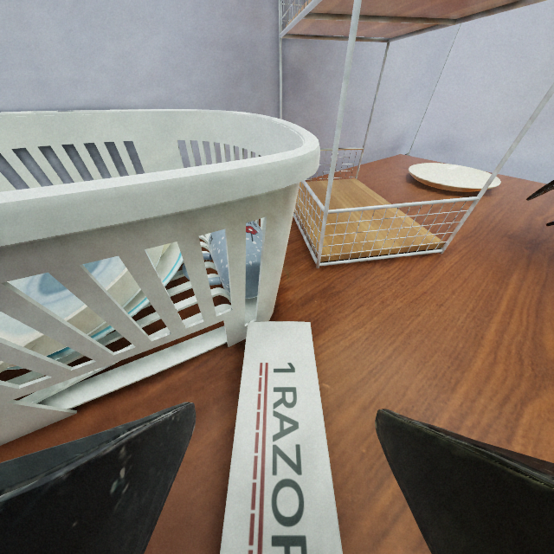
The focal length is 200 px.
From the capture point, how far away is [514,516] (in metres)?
0.036

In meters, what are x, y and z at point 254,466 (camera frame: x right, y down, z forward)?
(-0.013, 0.105, 0.109)

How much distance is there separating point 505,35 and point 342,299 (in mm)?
851

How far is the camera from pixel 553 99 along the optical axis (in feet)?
1.565

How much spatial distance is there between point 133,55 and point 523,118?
2.928ft

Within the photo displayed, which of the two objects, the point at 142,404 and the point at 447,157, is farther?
the point at 447,157

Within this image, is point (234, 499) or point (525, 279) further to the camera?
point (525, 279)

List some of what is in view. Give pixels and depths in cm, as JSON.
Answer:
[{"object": "white wire shelf", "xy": [451, 22], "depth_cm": 23.7}, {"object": "white razor box", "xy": [280, 432], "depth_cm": 11.9}, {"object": "cream round plate", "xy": [463, 177], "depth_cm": 53.1}, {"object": "white laundry basket", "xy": [30, 220], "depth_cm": 5.7}]

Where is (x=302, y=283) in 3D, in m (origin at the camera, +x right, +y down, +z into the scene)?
(0.033, 0.009, 0.257)

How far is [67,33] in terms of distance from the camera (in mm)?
220

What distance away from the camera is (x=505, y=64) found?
512mm

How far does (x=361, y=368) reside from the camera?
17.9 centimetres

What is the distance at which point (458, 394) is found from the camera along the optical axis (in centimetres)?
16.3

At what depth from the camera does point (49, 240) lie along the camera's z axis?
0.068m

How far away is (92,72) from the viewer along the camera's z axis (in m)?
0.243

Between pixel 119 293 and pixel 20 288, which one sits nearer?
pixel 119 293

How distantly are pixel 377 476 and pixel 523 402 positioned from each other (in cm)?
14.0

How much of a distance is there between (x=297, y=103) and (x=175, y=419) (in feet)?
1.780
